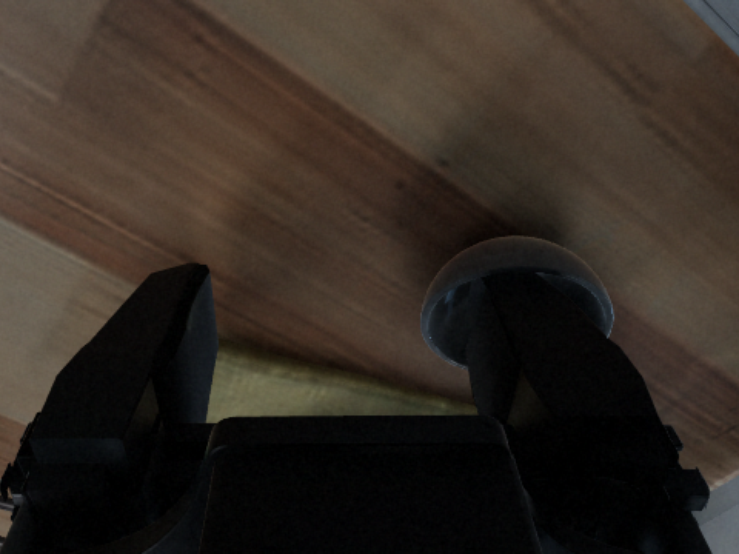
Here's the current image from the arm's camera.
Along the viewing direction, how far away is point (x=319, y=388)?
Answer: 15.2 centimeters
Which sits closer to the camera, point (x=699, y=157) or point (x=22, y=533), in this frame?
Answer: point (x=22, y=533)
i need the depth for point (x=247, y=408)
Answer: 15.4 centimeters
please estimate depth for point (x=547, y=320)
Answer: 10.6 centimeters
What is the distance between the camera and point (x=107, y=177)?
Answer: 12.2 centimeters
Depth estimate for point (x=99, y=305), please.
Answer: 14.1 centimeters
